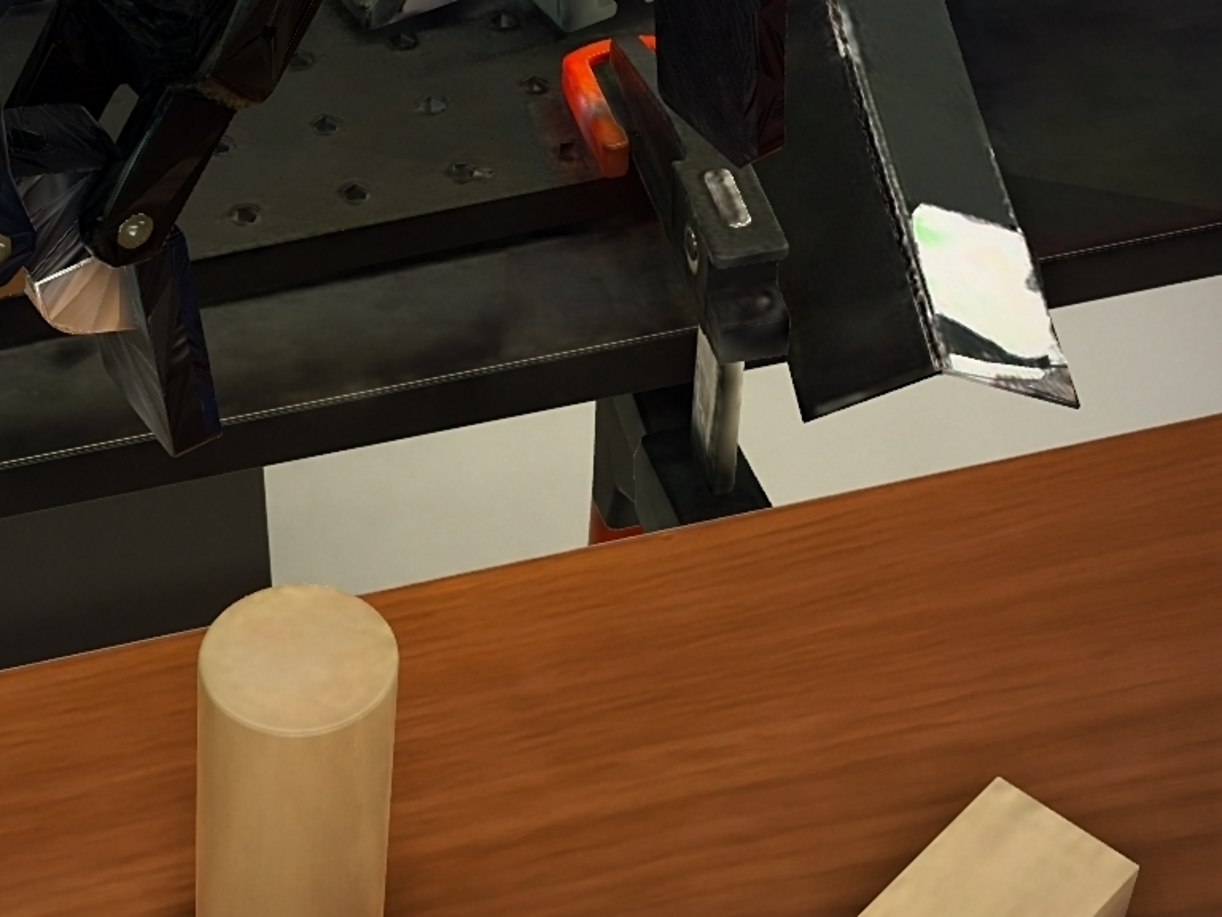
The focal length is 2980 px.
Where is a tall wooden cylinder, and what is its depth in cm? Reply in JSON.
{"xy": [314, 702], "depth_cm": 45.8}
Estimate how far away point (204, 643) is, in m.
0.466
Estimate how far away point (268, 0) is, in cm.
33.9
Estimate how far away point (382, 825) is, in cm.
47.7
